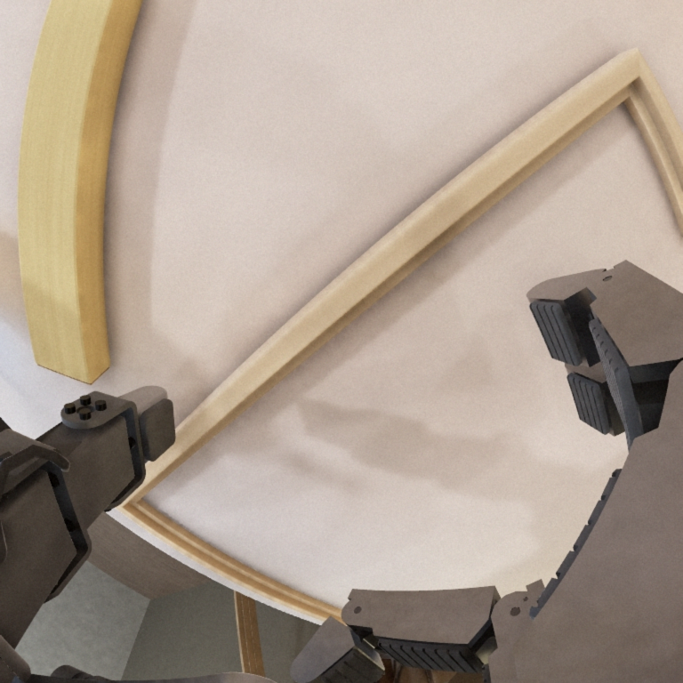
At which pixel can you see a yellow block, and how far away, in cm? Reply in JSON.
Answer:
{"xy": [56, 266], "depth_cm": 12.2}

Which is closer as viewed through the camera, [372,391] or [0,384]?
[372,391]

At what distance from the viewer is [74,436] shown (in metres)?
0.077

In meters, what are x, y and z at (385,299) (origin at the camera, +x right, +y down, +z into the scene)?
(0.018, -0.018, 0.145)

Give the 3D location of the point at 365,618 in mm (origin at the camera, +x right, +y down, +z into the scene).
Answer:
(8, 88, 88)

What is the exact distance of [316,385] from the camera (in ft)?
0.544

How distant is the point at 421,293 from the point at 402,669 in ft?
4.250

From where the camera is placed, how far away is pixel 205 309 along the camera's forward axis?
151 millimetres

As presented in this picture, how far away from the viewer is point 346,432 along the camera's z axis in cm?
17.7

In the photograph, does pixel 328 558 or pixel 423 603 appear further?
pixel 328 558

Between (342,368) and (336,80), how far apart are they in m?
0.123

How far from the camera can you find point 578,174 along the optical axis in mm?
115

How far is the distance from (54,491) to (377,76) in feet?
0.557

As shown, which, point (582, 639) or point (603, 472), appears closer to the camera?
point (582, 639)

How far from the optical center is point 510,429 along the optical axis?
17.3 centimetres

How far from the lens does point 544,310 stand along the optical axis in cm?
9.0

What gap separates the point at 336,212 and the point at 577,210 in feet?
0.344

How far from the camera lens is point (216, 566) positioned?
234 millimetres
